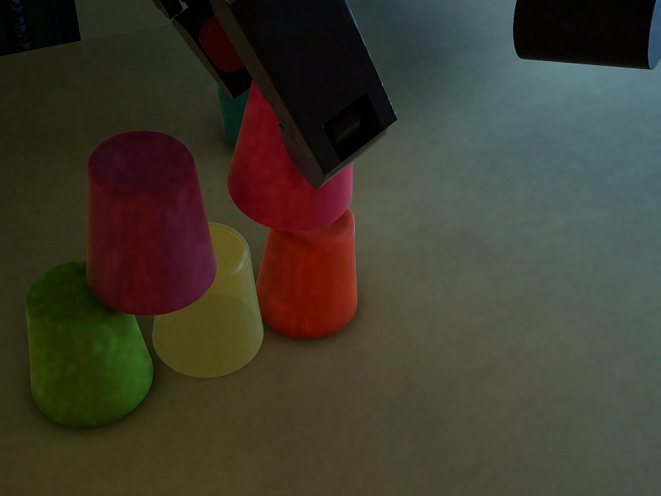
How far does the purple plastic cup @ column 131, row 219 sit from the green plastic cup @ column 84, row 337 (centimeters)? -> About 8.2 centimeters apart.
depth from camera for the point at column 562, row 41
Answer in centimeters. -> I'd estimate 21.6 centimeters.
Say the depth of the green plastic cup @ column 84, row 337. Answer in centimeters. -> 42.5 centimeters.
What's the distance from my viewpoint to the purple plastic cup @ column 131, row 219 (centimeters)? -> The camera is 38.8 centimeters from the purple plastic cup @ column 131, row 219.
Which sits in front relative to the camera, the point at column 582, row 172 or the point at column 114, row 442? -> The point at column 114, row 442 is nearer the lens.
